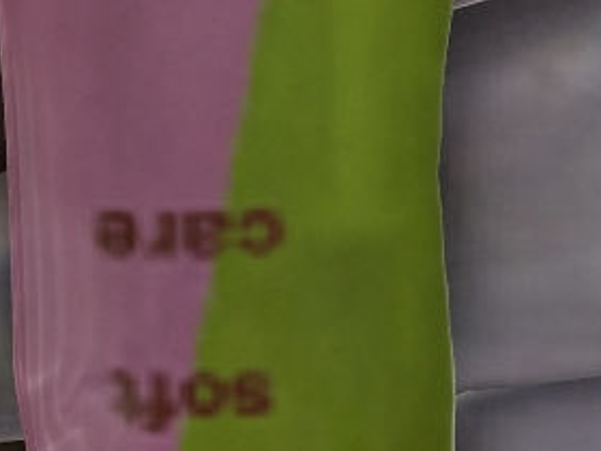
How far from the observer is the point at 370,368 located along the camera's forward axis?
2.81 inches

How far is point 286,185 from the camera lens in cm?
7.0

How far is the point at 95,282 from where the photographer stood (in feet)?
0.23

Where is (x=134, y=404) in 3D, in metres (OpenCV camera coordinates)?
(-0.009, 0.010, 0.071)

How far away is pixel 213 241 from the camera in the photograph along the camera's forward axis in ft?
0.23

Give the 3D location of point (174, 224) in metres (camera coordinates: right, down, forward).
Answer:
(-0.006, 0.000, 0.069)

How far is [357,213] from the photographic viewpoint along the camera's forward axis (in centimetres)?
7.1

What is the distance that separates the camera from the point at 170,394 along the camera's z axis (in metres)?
0.07

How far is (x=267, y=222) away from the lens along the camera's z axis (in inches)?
2.74

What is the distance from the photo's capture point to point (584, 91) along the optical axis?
8.6cm

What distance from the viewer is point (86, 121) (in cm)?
6.9

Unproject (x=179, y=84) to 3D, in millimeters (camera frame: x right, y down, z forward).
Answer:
(-6, -7, 68)
